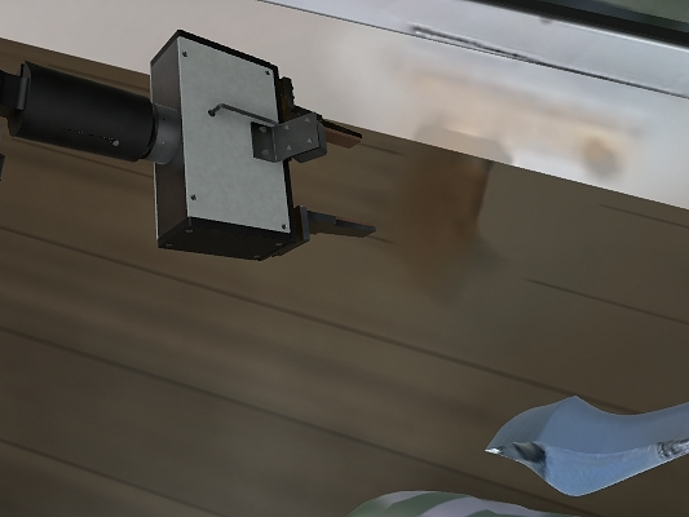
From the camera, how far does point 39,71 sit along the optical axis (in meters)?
0.355

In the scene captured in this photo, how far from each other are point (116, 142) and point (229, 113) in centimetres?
8.3

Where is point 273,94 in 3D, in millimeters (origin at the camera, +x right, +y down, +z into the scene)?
(-52, -119, 472)

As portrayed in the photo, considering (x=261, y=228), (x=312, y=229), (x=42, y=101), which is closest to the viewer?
(x=42, y=101)

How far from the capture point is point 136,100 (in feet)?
1.287

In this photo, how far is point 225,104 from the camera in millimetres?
438

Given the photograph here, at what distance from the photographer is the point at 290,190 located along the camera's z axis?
0.453m

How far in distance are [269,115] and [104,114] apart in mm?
125

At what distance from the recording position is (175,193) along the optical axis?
16.04 inches

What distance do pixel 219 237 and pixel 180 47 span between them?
130 mm

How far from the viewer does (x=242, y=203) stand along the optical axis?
42.1 centimetres

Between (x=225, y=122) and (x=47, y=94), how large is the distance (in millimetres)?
116

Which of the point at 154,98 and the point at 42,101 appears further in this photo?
the point at 154,98

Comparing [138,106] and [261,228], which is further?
[261,228]

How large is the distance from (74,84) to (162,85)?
8.1 centimetres

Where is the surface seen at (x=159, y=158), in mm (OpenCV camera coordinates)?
(-119, -64, 413)

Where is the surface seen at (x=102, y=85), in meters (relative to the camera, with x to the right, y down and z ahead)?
(-0.144, -0.103, 0.382)

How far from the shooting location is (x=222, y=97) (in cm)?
43.8

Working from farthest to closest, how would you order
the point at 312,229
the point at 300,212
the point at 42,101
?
the point at 312,229, the point at 300,212, the point at 42,101

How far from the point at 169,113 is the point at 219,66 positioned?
58mm

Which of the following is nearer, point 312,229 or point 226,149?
point 226,149

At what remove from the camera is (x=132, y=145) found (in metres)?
0.392

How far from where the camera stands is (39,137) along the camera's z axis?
365 mm
